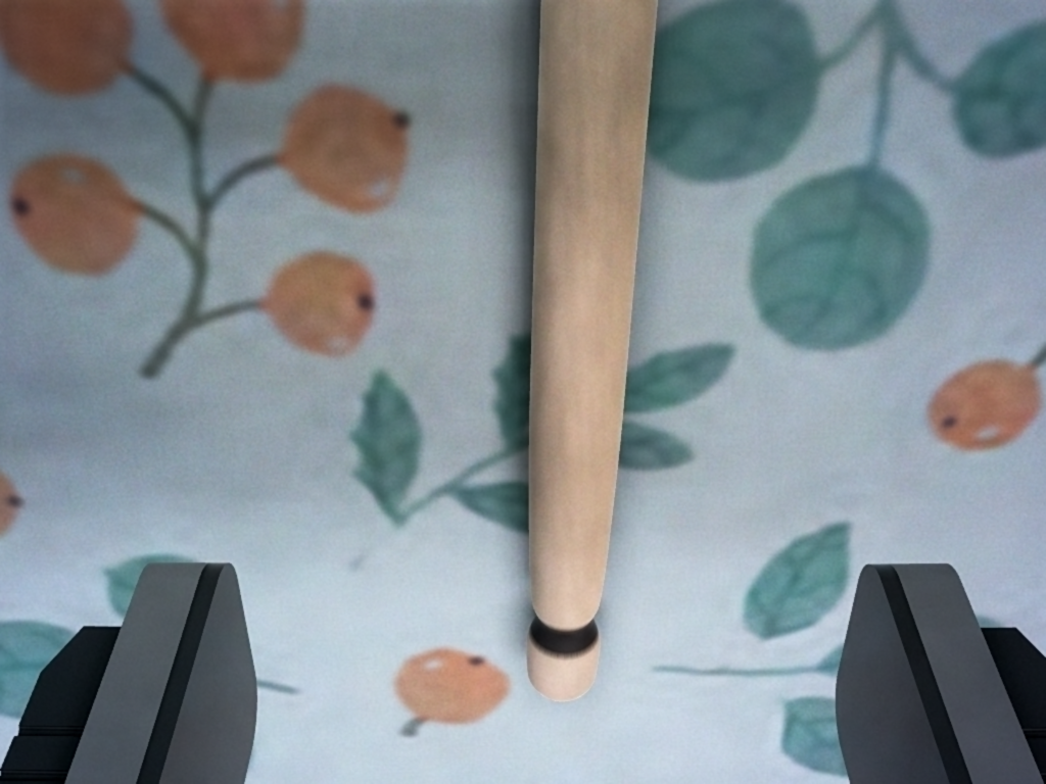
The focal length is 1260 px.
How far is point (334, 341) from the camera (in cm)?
22.2
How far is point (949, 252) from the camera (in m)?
0.215
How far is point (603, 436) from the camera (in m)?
0.217
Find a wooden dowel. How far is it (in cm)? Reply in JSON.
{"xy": [584, 344], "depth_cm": 20.4}
